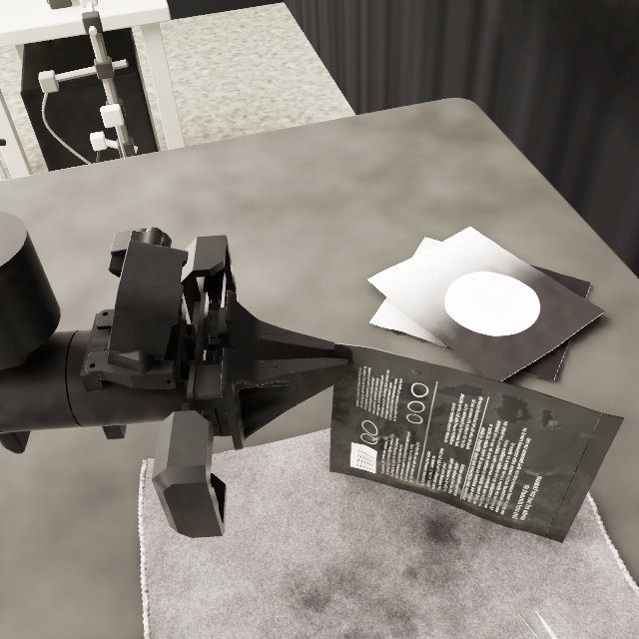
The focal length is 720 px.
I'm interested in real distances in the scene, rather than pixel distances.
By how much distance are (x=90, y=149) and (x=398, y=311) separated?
45.01 inches

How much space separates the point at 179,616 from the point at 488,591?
191 mm

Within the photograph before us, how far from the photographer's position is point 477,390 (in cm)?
40.0

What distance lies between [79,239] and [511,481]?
1.645 ft

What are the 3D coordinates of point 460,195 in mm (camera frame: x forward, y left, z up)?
(751, -148, 130)

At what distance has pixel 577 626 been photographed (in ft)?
1.39

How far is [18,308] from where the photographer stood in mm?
356

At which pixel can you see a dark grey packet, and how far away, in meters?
(407, 419), 0.433 meters

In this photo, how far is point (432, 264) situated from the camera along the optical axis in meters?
0.66

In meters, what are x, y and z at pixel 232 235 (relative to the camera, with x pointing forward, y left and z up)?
(0.724, 0.088, 0.085)

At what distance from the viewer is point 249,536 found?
47.9 cm

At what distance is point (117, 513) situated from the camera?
1.640 feet

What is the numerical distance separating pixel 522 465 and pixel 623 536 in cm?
10.8

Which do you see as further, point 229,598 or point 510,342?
point 510,342

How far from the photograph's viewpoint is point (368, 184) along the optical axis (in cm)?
77.6

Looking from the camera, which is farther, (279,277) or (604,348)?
(279,277)

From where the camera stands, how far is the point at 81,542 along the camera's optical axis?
1.593 feet

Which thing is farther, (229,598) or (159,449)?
(229,598)

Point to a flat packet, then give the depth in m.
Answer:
(493,324), 0.598 m
